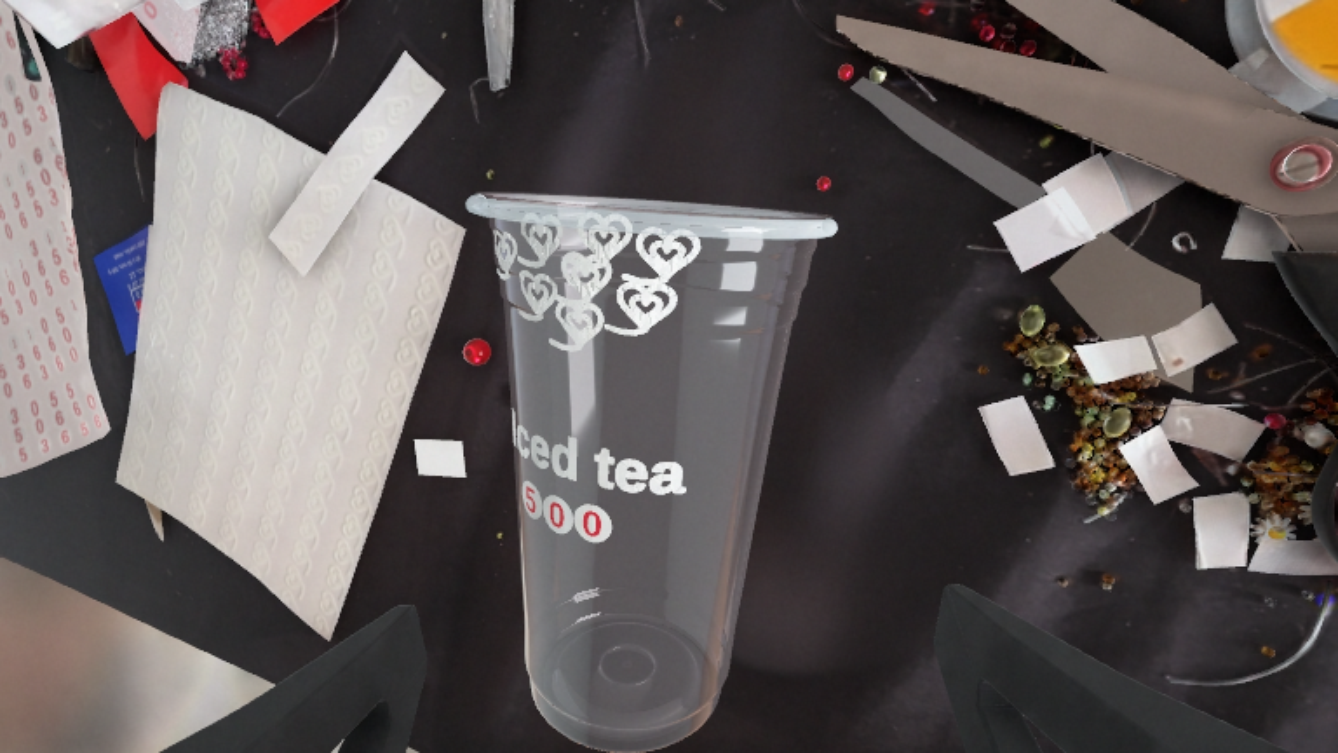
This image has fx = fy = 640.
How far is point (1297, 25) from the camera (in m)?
0.135
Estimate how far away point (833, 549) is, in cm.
20.4
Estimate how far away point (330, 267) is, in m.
0.254
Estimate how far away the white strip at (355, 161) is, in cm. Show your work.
Actual size: about 9.1 cm
Edge pixels: (284, 256), (424, 70)
Size in the image = sqrt((424 - 284)^2 + (256 - 70)^2) = 233 px
Depth = focal length * actual size / size in the image = 640 * 9.1 / 233 = 25.0 cm
